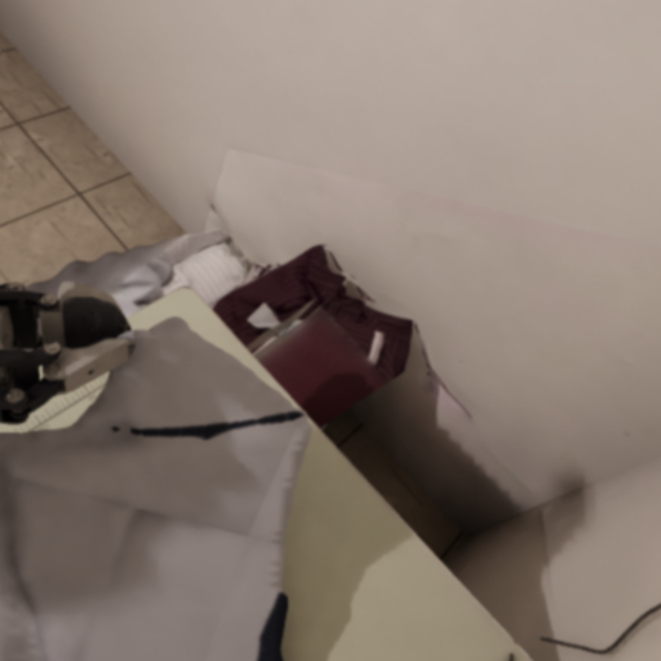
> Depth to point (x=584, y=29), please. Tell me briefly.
Point (x=584, y=29) has a depth from the camera of 22.6 in.
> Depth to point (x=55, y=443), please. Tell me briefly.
Point (x=55, y=443) has a depth from the camera of 15.1 in.
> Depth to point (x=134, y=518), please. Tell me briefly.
Point (x=134, y=518) has a depth from the camera of 16.2 in.
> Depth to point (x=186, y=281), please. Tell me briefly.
Point (x=186, y=281) has a depth from the camera of 49.1 in.
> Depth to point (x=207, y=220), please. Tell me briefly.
Point (x=207, y=220) has a depth from the camera of 56.4 in.
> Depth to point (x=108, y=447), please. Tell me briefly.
Point (x=108, y=447) has a depth from the camera of 15.3 in.
